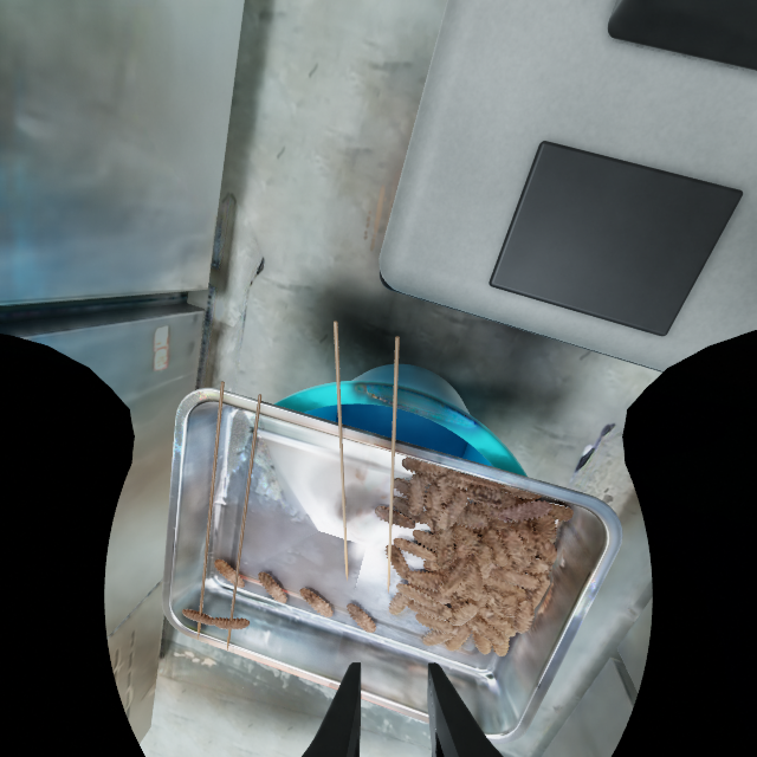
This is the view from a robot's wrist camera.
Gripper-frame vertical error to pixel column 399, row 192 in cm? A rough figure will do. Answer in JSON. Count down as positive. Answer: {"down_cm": -27}
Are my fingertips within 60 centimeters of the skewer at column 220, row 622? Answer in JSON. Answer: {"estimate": true}
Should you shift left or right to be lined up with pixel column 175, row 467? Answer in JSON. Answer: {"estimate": "left"}
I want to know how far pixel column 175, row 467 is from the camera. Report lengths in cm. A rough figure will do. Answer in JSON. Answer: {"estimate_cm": 34}
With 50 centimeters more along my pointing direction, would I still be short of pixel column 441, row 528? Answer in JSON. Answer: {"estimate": false}
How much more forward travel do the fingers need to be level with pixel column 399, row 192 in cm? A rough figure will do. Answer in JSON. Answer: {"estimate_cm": 34}
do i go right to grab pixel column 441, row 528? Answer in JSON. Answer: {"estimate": true}
